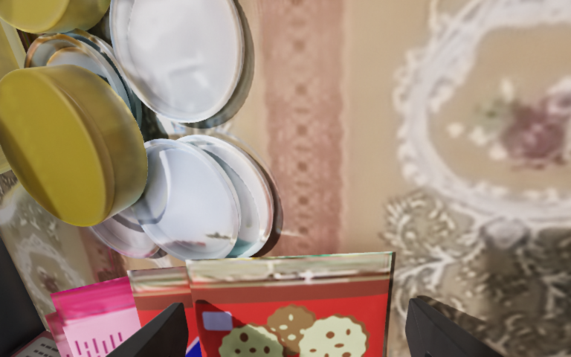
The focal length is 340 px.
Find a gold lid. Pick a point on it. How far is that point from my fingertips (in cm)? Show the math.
Where the fingertips would meet: at (296, 316), depth ≈ 10.5 cm
Gold lid: at (83, 146), depth ≈ 10.8 cm
Forward = object depth − fingertip depth = 10.8 − 10.5 = 0.3 cm
Right of the fingertips ≈ -6.7 cm
Down from the fingertips ≈ -5.3 cm
Total distance = √(forward² + right² + down²) = √(0.3² + (-6.7)² + (-5.3)²) = 8.5 cm
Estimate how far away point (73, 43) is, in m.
0.112
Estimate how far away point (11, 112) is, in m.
0.116
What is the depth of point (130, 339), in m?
0.080
